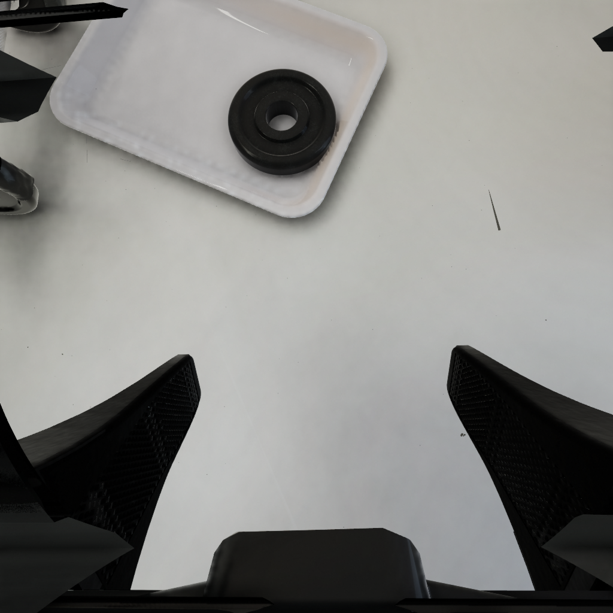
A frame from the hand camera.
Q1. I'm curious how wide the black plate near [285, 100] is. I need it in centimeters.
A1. Around 9.3 centimeters, I'd say.

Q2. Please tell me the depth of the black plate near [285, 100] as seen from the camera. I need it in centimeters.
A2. Depth: 27.8 centimeters.

